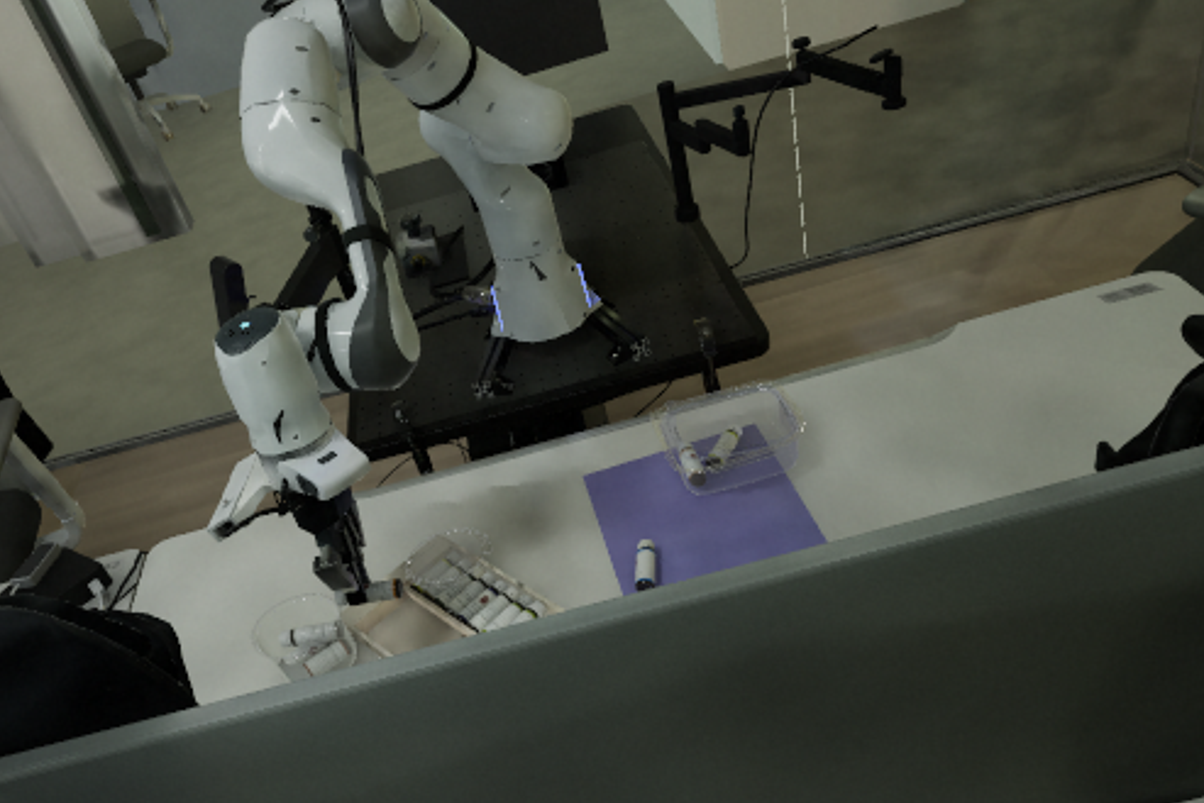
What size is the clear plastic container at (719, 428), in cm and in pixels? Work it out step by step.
Real size ≈ 18.8 cm
Edges: (664, 453), (803, 418)
Apparent size = √((803 − 664)² + (453 − 418)²) = 143 px
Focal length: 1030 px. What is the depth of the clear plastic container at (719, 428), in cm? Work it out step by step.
Depth = focal length × real size ÷ apparent size = 1030 × 18.8 ÷ 143 = 135.4 cm
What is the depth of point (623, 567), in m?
1.319
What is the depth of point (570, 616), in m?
0.715
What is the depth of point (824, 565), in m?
0.695
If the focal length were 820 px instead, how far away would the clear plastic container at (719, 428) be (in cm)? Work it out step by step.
Depth = focal length × real size ÷ apparent size = 820 × 18.8 ÷ 143 = 107.8 cm
